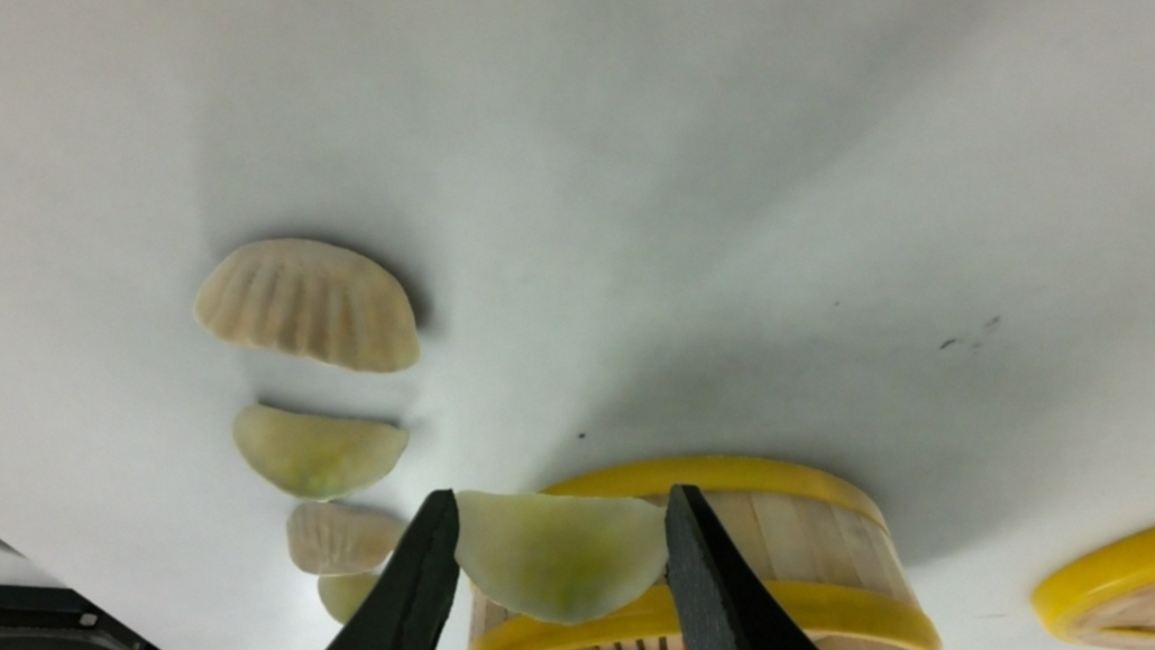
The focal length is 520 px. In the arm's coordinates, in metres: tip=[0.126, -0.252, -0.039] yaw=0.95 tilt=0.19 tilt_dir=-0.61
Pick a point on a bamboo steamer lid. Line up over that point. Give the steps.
Bamboo steamer lid: pixel (1123, 609)
Going straight down, the gripper lands at: (559, 358)
Gap right in the image ≈ 0.310 m
Gap up in the image ≈ -0.173 m
Image right, in the arm's axes = (cos(yaw), sin(yaw)) = (cos(0.95), sin(0.95)) = (0.582, 0.813)
Image up, in the arm's axes = (-sin(yaw), cos(yaw)) = (-0.813, 0.582)
Move = gap right × image right + gap up × image up = 0.310 × (0.582, 0.813) + (-0.173) × (-0.813, 0.582) = (0.321, 0.151) m
Goal = tip + move = (0.126, -0.252) + (0.321, 0.151) = (0.447, -0.101) m
Distance to move = √(0.321² + 0.151²) = 0.355 m
Lined up to begin with (within 0.02 m)? 0.355 ≥ 0.02, so no
